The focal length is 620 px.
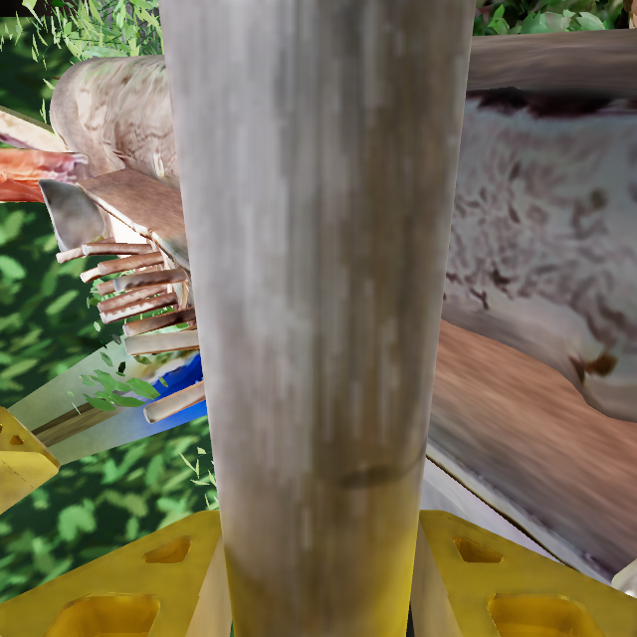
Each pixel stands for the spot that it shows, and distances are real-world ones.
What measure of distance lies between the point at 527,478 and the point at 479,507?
2.6cm

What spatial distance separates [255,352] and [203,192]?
0.051 ft

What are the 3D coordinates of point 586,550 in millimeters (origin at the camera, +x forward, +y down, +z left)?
(141, 53, -61)

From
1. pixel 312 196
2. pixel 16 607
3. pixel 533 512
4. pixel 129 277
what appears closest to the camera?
pixel 312 196

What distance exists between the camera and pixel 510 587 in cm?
7.4

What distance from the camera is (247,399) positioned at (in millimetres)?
62

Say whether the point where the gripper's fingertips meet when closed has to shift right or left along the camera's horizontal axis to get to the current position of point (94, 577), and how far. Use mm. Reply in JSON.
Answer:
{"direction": "left", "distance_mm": 28}

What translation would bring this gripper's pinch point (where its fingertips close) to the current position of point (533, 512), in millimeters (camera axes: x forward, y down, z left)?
(57, 15, -53)

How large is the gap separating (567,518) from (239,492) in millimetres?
109

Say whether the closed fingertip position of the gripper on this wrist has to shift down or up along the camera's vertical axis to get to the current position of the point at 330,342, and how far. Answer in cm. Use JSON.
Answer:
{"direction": "up", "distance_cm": 3.1}

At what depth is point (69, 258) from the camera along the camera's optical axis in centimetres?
52.6

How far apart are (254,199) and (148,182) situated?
1.731 ft

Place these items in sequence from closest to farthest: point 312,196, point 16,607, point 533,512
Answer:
1. point 312,196
2. point 16,607
3. point 533,512

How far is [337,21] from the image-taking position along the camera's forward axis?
43 mm

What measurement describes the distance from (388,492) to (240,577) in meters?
0.025

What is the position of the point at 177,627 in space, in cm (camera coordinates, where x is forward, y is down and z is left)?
(6.7, 3.3, 1.5)

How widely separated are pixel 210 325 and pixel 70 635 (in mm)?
42

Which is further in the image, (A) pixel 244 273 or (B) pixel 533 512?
(B) pixel 533 512

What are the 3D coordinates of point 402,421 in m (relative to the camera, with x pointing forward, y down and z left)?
(0.065, 0.011, -0.009)

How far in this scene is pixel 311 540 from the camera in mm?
70

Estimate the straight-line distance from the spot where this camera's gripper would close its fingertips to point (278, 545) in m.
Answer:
0.027

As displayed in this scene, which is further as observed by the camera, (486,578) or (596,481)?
(596,481)

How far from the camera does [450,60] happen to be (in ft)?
0.160

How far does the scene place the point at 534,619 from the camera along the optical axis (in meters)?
0.075

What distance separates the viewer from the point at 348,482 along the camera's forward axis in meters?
0.066

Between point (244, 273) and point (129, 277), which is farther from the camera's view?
point (129, 277)

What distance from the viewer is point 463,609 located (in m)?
0.070
